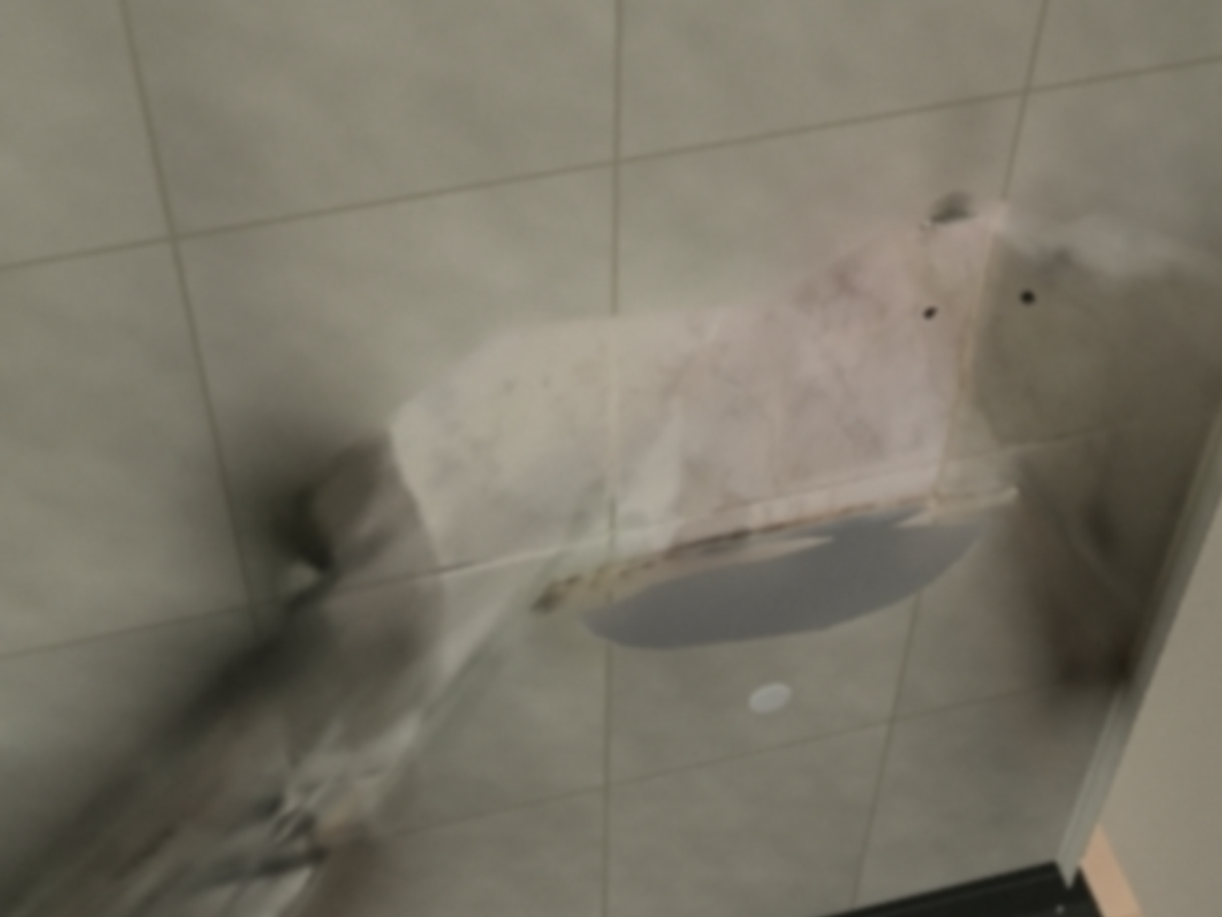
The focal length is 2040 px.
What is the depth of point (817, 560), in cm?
187.8
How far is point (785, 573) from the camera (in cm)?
188.1
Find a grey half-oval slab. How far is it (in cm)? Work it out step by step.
Location: (791, 581)
Opposite edges: (581, 624), (974, 545)
Size in pixels = sqrt((974 - 581)**2 + (624 - 545)**2) = 401 px
True size ~ 38.4 cm
Distance = focal length * true size / size in pixels = 2040 * 38.4 / 401 = 195.4 cm
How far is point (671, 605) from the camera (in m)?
1.871
